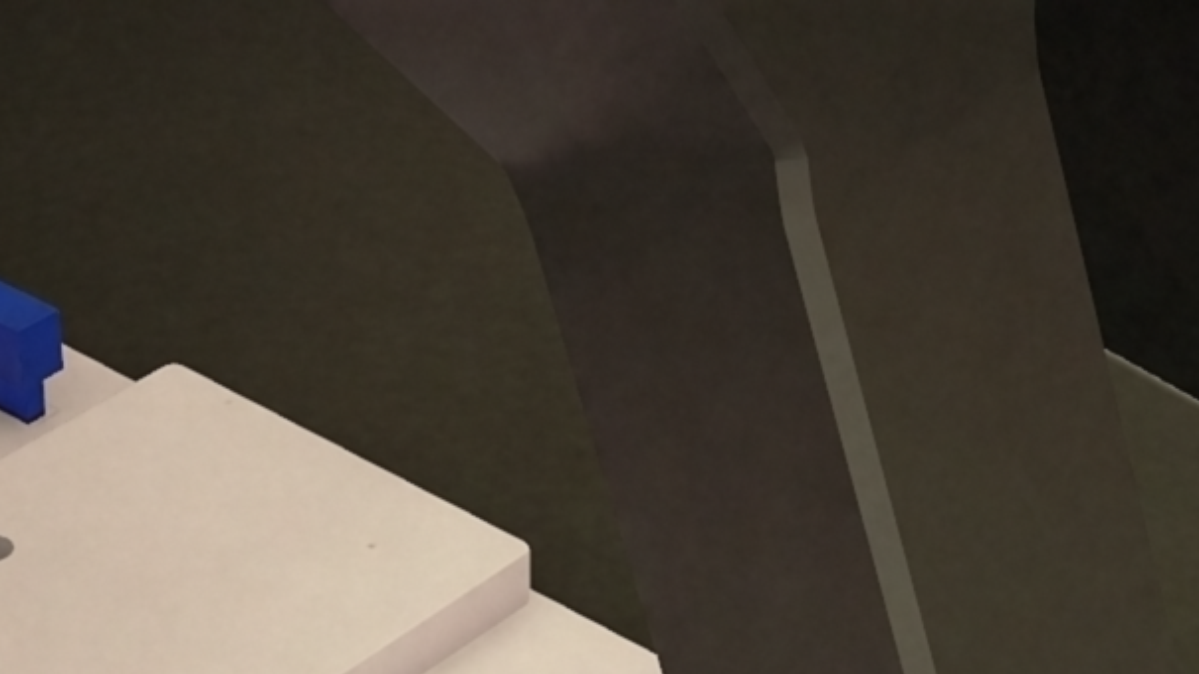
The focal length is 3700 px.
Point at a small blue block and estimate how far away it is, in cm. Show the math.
Location: (30, 351)
Edge pixels: (2, 283), (22, 422)
Apparent size = √((22 − 2)² + (422 − 283)²) = 140 px
Actual size ≈ 3.1 cm
Distance from the camera = focal length × actual size ÷ apparent size = 3700 × 3.1 ÷ 140 = 81.9 cm
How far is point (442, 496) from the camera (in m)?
0.812
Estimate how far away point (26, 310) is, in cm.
80.7
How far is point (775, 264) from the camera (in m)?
0.325
